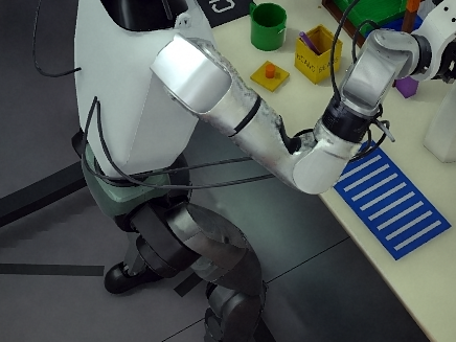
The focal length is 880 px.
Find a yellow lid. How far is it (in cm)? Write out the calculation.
Location: (268, 78)
Edges: (257, 69), (281, 83)
Apparent size = √((281 - 257)² + (83 - 69)²) = 28 px
Physical size ≈ 4.7 cm
Depth = focal length · physical size / apparent size = 880 · 4.7 / 28 = 147.7 cm
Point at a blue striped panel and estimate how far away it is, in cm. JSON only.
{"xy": [391, 201], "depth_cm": 129.8}
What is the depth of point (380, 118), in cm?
138.9
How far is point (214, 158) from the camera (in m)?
2.29
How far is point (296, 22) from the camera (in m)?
1.50
